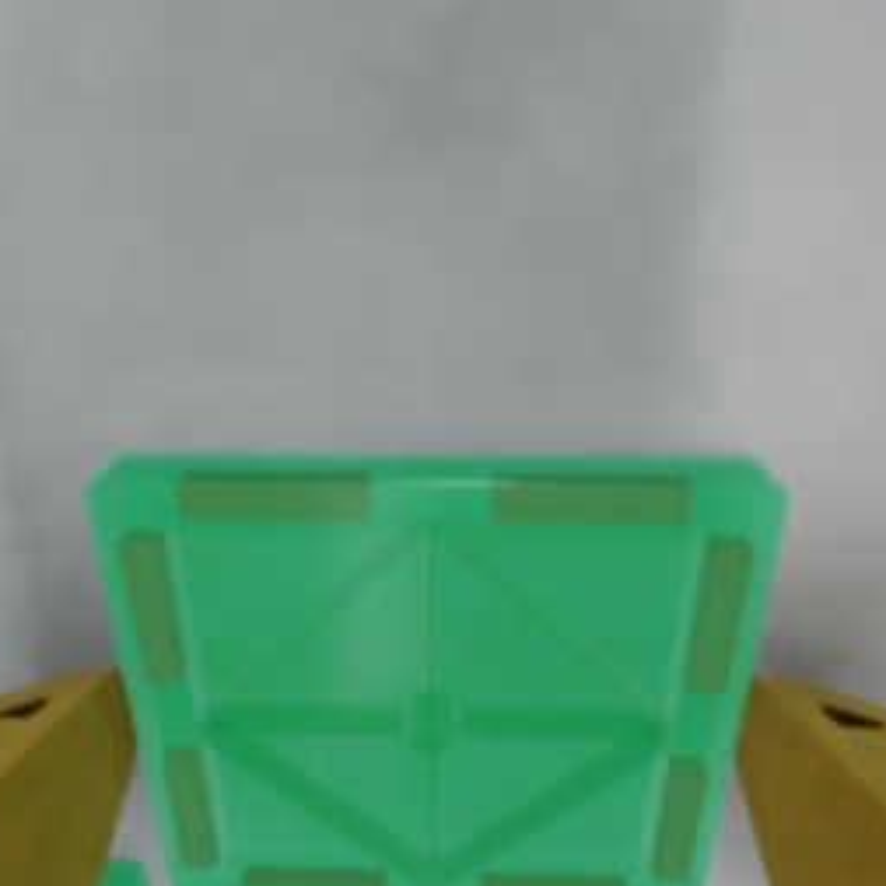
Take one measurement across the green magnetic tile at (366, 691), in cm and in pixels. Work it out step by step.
Real size ≈ 7.4 cm
Edge pixels: (126, 690), (745, 695)
Size in pixels = √((745 - 126)² + (695 - 690)²) = 619 px
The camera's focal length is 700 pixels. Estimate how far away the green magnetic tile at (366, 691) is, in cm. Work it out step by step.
Distance from the camera = focal length × real size / size in pixels = 700 × 7.4 / 619 = 8.4 cm
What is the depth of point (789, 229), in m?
0.071
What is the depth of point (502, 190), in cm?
7.1
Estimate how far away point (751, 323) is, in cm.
7.5
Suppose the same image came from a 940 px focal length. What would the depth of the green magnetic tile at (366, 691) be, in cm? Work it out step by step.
Distance from the camera = focal length × real size / size in pixels = 940 × 7.4 / 619 = 11.2 cm
